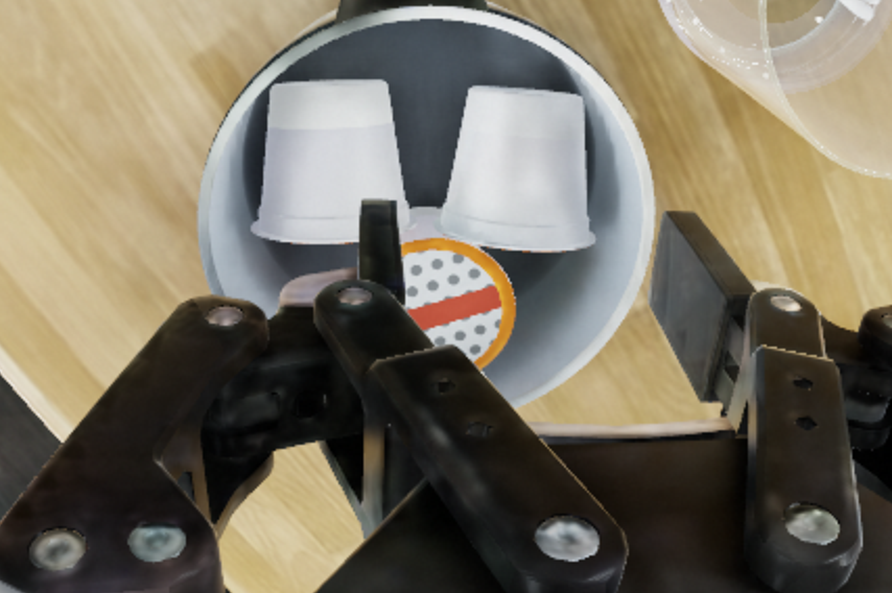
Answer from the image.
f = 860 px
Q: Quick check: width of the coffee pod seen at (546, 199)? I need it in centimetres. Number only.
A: 3.9
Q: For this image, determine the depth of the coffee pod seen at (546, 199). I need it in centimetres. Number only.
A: 24.3
